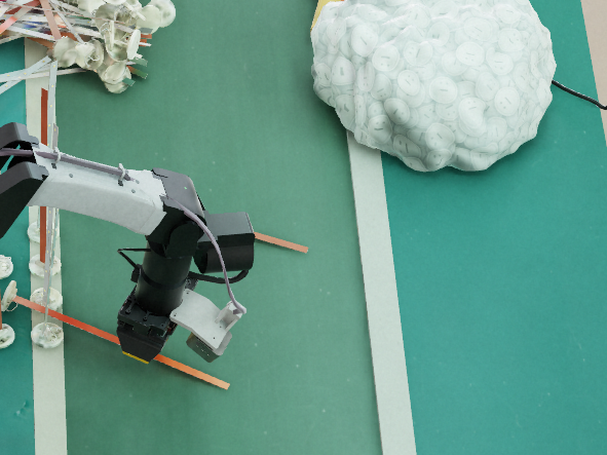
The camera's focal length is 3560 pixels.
What's the depth of the point at (83, 92) in this frame? Use feet.

approximately 15.4 ft

Report the depth value at the point at (6, 268). Use feet.

approximately 14.6 ft

How far off is the point at (533, 67) from the point at (6, 268)? Use feet.

approximately 2.4 ft

What's the distance to the point at (593, 256) from the camera position? Use feet.

approximately 14.9 ft

Let me know the depth of the point at (580, 352). Use feet.

approximately 14.5 ft

